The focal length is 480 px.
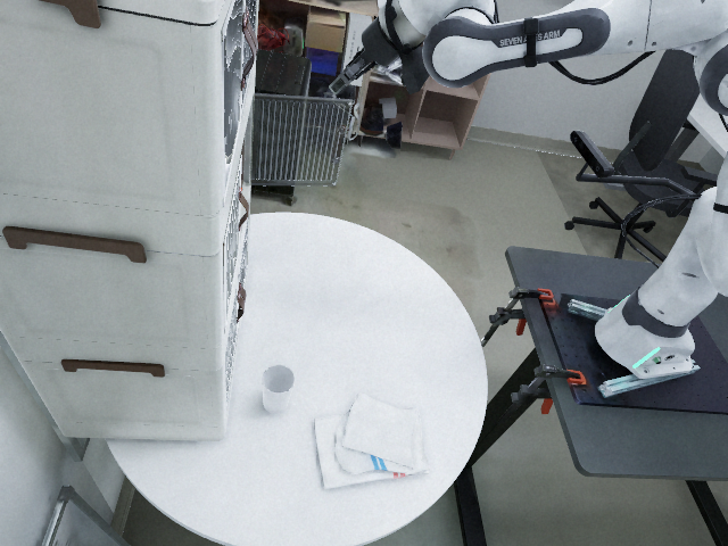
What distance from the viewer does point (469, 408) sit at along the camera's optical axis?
1.115 m

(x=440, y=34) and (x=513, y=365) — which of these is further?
(x=513, y=365)

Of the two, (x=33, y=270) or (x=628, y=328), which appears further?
(x=628, y=328)

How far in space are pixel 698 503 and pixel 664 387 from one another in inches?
42.35

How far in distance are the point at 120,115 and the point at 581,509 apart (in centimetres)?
197.3

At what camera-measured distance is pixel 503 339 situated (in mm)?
2256

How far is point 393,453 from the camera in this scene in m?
0.982

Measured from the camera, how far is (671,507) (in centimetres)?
185.0

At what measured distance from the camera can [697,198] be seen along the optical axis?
0.927m

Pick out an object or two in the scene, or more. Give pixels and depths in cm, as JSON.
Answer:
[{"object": "cup", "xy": [276, 379], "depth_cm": 101.3}, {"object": "white towels", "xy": [342, 478], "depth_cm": 93.9}, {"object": "white towel", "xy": [370, 428], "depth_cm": 99.8}]

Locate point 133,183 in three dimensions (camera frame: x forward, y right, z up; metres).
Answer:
(0.491, -0.236, 0.091)

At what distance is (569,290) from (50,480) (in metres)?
1.249

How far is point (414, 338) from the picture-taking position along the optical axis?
1221 mm

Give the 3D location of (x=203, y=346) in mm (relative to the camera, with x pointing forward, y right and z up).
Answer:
(708, -238, -108)

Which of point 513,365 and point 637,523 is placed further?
point 513,365

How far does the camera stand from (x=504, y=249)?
2706mm

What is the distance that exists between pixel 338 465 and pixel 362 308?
0.419 m

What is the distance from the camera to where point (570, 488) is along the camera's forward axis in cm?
182.2
